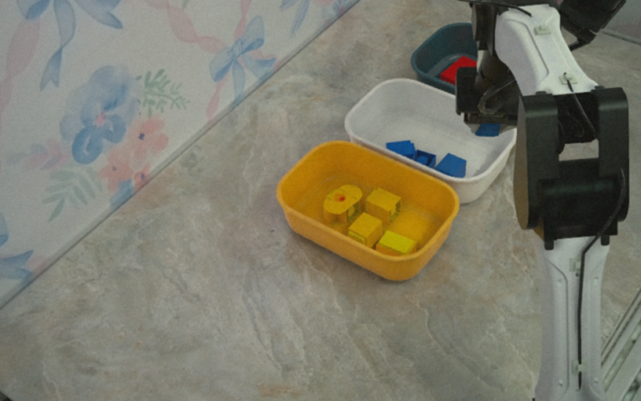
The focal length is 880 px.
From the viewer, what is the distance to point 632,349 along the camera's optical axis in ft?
3.662

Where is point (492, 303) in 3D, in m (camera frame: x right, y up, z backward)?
(0.230, -0.137, -1.176)

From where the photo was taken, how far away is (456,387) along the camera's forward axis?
3.577 ft

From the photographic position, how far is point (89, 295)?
122.5cm

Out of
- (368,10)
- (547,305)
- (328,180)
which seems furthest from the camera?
(368,10)

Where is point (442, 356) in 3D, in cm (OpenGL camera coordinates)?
(15.6, -19.9, -112.2)

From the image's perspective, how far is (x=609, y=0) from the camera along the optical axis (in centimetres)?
122.3

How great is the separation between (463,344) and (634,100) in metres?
0.567

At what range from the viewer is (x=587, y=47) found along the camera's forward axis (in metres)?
1.544

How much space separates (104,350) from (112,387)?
0.061 meters

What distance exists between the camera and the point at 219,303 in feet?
3.944

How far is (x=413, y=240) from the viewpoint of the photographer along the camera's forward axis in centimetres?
125.7

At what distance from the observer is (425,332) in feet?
3.769

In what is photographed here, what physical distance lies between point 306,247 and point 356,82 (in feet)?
1.250

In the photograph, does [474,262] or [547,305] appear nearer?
[547,305]

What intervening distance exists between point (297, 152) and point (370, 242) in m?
0.239

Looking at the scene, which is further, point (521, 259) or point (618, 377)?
point (521, 259)
